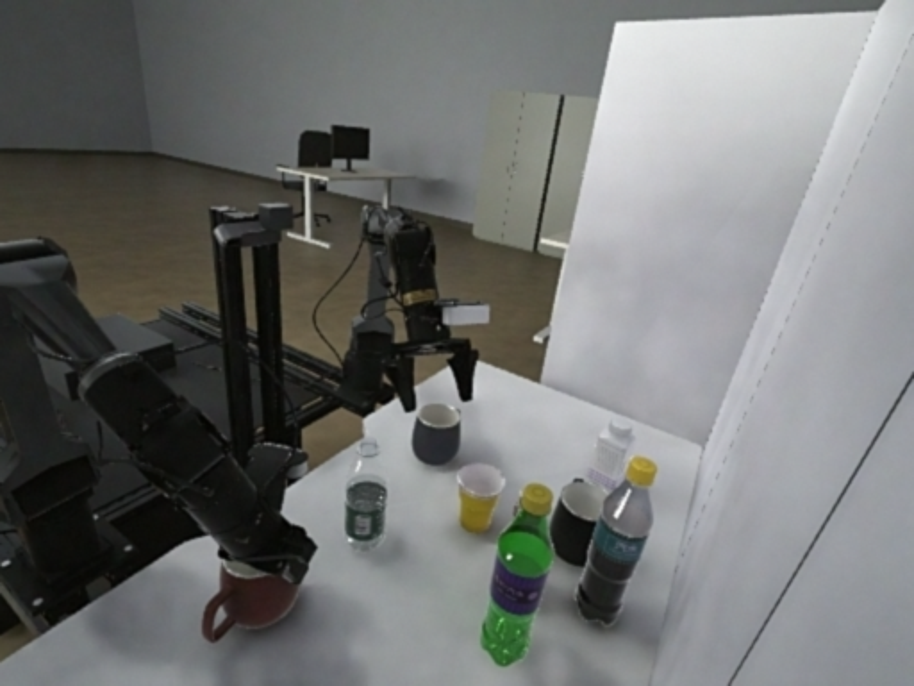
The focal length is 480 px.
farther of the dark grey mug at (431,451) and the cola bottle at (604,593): The dark grey mug.
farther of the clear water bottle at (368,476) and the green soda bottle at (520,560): The clear water bottle.
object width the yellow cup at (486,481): 0.061 m.
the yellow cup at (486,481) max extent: 0.103 m.
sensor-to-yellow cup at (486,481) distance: 0.765 m.
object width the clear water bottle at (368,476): 0.060 m.
